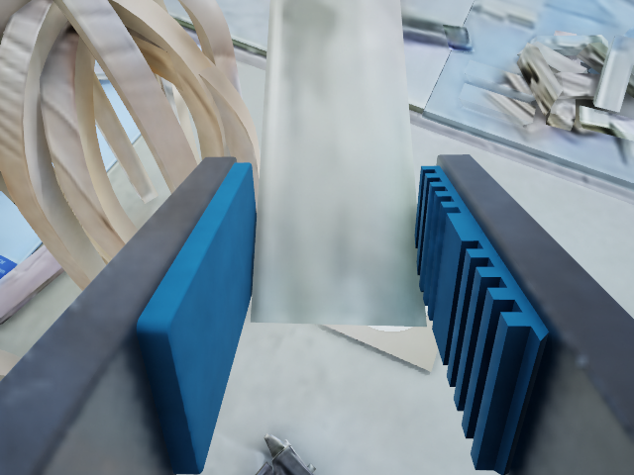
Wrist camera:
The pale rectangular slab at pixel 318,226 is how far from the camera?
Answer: about 0.083 meters
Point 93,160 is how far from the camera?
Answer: about 0.214 meters
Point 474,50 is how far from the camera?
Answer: about 0.615 meters
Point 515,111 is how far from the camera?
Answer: about 0.549 meters
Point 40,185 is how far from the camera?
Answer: about 0.216 meters
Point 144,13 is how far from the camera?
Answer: about 0.208 meters
